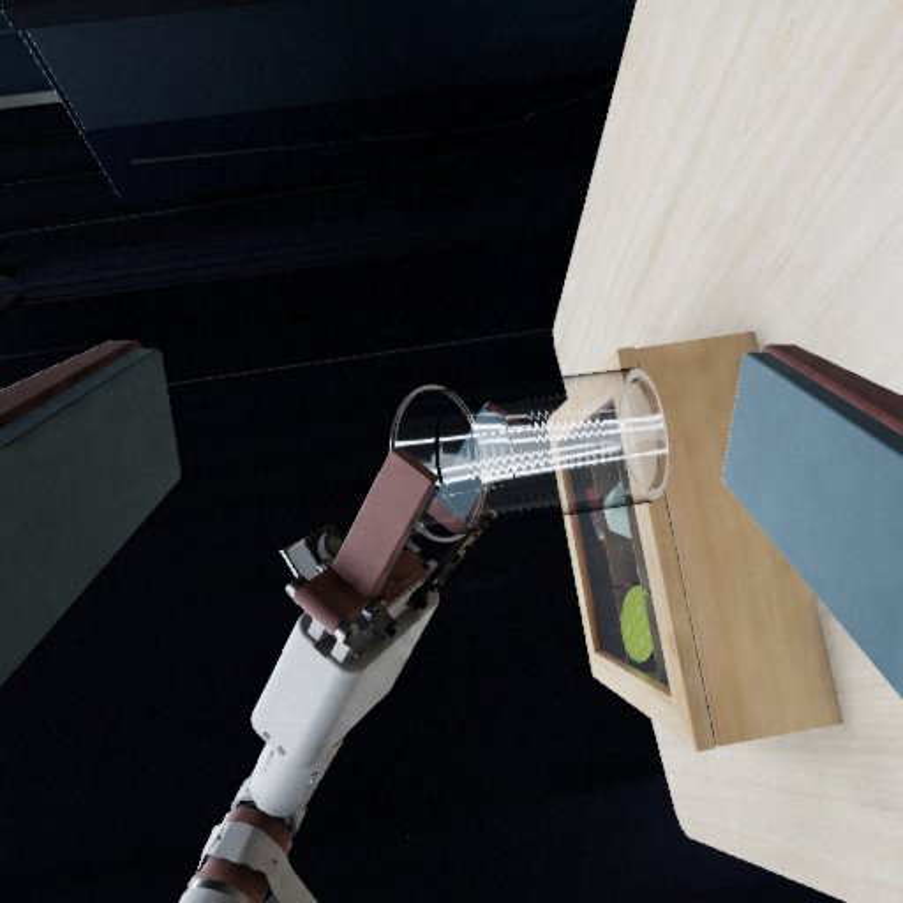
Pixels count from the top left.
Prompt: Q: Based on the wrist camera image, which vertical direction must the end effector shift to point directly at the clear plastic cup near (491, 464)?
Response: Head down to aim at the clear plastic cup near (491, 464).

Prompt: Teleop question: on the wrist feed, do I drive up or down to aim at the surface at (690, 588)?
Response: Down, toward the surface at (690, 588).

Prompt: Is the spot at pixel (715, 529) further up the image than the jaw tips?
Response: No.

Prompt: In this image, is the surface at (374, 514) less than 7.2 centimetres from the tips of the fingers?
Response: no

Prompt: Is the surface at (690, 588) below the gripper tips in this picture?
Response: Yes.

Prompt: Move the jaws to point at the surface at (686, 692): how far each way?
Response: Just 12.9 centimetres to the right and 23.8 centimetres down.

